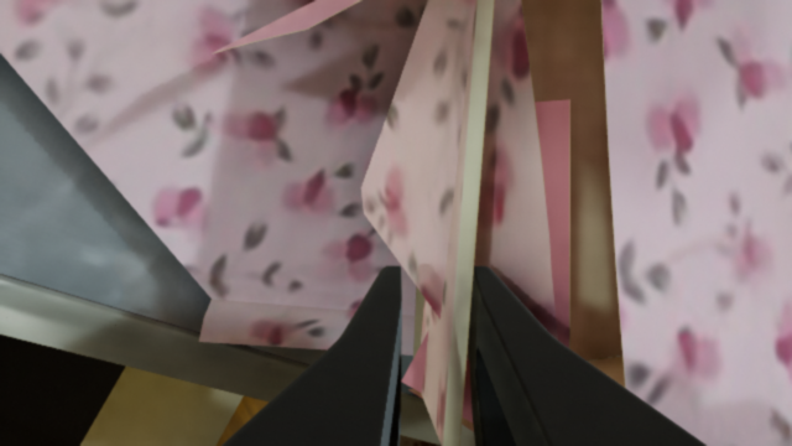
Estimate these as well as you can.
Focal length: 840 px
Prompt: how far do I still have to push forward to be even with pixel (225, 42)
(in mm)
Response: 63 millimeters

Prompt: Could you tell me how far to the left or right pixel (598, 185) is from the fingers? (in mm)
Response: 46 millimeters to the right

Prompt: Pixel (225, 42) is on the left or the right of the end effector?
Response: Left

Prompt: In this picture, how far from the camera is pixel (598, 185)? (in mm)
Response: 218 millimeters

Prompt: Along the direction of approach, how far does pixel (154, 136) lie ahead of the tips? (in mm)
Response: 51 millimeters

